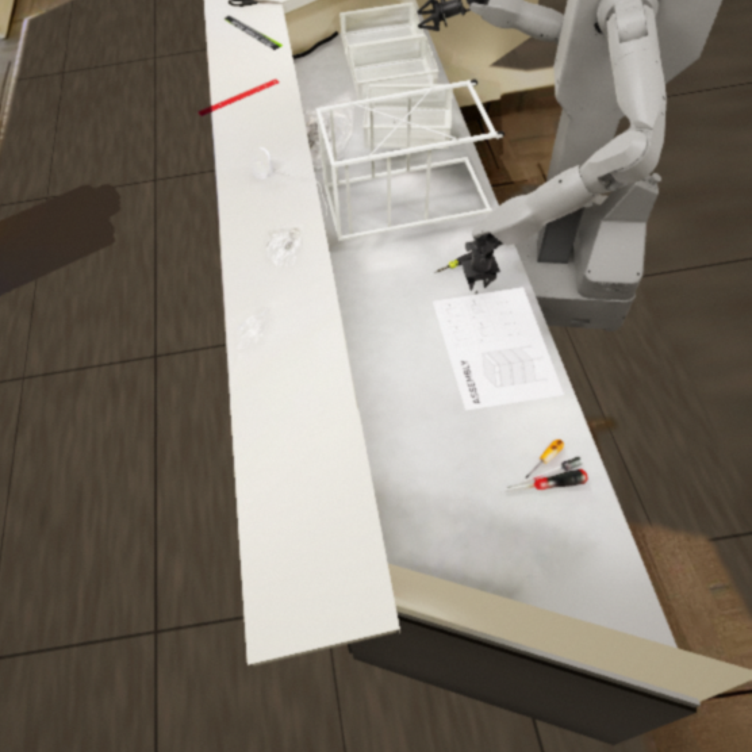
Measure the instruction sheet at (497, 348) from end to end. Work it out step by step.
Actual size ≈ 28.9 cm
Edges: (451, 362), (540, 335)
Size in the image = √((540 - 451)² + (362 - 335)²) = 93 px
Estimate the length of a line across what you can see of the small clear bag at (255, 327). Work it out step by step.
Actual size ≈ 12.7 cm
Edges: (235, 345), (270, 314)
Size in the image = √((270 - 235)² + (345 - 314)²) = 47 px
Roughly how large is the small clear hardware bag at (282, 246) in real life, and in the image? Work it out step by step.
Actual size ≈ 10.3 cm
Edges: (265, 246), (301, 246)
Size in the image = 301 - 265 = 36 px
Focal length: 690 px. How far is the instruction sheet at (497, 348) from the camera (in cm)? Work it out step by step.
Depth = focal length · actual size / size in the image = 690 · 28.9 / 93 = 214.4 cm
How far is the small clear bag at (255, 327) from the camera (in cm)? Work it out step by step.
Depth = focal length · actual size / size in the image = 690 · 12.7 / 47 = 186.4 cm
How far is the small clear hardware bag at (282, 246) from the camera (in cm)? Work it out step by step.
Depth = focal length · actual size / size in the image = 690 · 10.3 / 36 = 197.4 cm
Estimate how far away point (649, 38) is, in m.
1.783
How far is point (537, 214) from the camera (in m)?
1.849
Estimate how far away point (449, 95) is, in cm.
268.2
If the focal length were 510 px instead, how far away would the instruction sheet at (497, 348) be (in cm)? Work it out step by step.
Depth = focal length · actual size / size in the image = 510 · 28.9 / 93 = 158.5 cm
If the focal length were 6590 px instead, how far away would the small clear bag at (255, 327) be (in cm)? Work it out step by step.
Depth = focal length · actual size / size in the image = 6590 · 12.7 / 47 = 1780.7 cm
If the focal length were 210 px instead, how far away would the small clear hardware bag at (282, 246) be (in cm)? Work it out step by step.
Depth = focal length · actual size / size in the image = 210 · 10.3 / 36 = 60.1 cm
